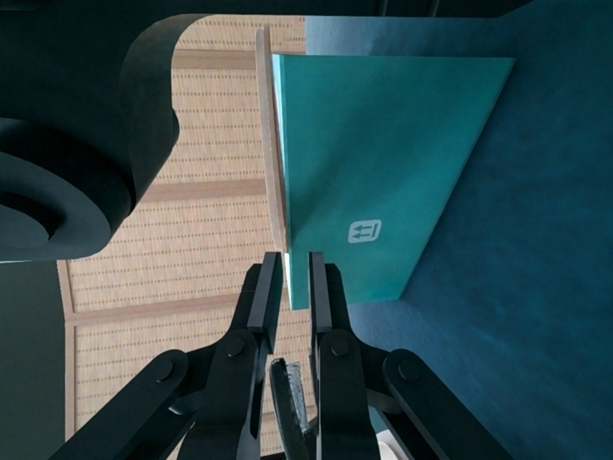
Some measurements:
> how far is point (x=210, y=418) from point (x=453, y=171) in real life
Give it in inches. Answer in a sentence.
The direct distance between point (x=453, y=171) and point (x=210, y=418) works out to 5.6 inches.
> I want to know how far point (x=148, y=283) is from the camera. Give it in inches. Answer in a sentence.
The depth of point (x=148, y=283) is 37.3 inches.
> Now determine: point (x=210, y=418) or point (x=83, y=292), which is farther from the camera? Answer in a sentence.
Of point (x=210, y=418) and point (x=83, y=292), the one with the larger depth is point (x=83, y=292).
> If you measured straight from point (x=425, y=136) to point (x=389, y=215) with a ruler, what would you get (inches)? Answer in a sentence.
The estimated distance from point (x=389, y=215) to point (x=425, y=136) is 1.8 inches.
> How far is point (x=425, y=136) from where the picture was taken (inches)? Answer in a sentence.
Along the camera's viewing axis, point (x=425, y=136) is 4.0 inches out.
